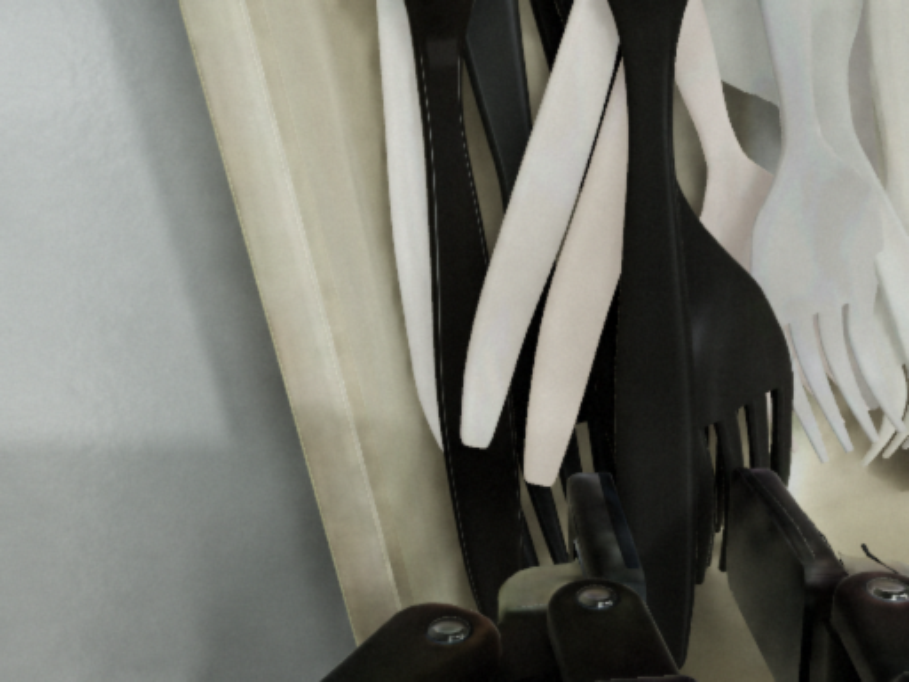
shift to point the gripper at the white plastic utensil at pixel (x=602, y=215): 0.011 meters left, 0.050 meters up
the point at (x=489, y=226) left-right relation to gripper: Left
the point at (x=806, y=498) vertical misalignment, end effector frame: 0.014 meters down
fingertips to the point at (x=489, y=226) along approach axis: 0.024 meters
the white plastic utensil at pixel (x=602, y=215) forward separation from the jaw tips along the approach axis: 0.012 meters
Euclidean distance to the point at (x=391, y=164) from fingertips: 0.076 meters
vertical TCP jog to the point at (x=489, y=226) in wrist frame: 0.046 meters up
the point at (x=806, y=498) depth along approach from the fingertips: 0.041 meters
